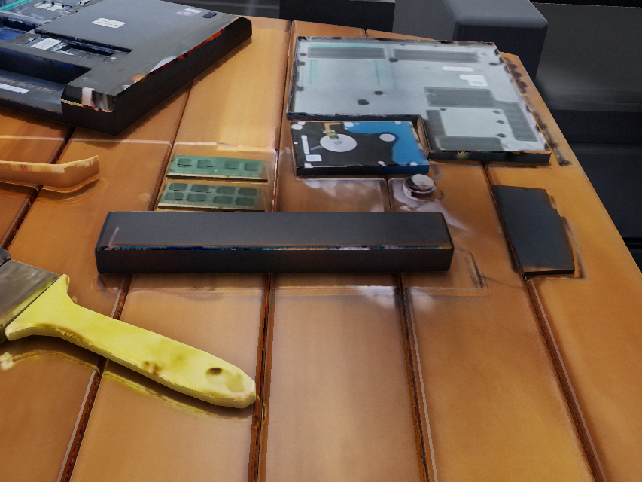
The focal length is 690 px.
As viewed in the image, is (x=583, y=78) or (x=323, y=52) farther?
(x=583, y=78)

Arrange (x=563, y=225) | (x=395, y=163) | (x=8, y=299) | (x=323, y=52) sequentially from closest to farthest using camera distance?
(x=8, y=299), (x=563, y=225), (x=395, y=163), (x=323, y=52)

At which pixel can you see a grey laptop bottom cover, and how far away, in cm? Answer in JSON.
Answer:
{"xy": [456, 123], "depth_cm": 57.1}

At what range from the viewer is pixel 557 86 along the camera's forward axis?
1.568m

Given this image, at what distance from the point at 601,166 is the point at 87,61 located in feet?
4.508

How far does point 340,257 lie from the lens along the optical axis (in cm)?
41.1

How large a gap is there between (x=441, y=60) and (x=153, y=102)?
282mm

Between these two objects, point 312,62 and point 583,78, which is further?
point 583,78

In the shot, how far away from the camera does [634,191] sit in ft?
5.545

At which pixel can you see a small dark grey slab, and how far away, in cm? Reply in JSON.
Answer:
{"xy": [552, 243], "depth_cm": 44.8}

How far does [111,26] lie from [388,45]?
0.872 ft

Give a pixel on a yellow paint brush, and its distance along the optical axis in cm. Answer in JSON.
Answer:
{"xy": [28, 294], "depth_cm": 37.5}

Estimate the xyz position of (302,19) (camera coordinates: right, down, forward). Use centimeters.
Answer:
(-2.3, -27.2, 85.1)

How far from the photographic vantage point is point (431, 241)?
1.365 feet

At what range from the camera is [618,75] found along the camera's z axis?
5.381ft

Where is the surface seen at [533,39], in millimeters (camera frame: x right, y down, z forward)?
(444, -421, 1437)

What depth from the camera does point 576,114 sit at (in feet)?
5.118

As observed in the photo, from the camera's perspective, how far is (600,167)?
164.3 centimetres

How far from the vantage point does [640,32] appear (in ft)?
6.207

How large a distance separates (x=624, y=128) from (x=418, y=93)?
3.803 ft

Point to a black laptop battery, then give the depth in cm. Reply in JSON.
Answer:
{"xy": [326, 234], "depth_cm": 41.6}

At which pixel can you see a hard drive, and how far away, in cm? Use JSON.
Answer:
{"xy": [386, 145], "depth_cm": 53.1}

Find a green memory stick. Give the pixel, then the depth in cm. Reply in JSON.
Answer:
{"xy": [217, 201], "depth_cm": 47.1}
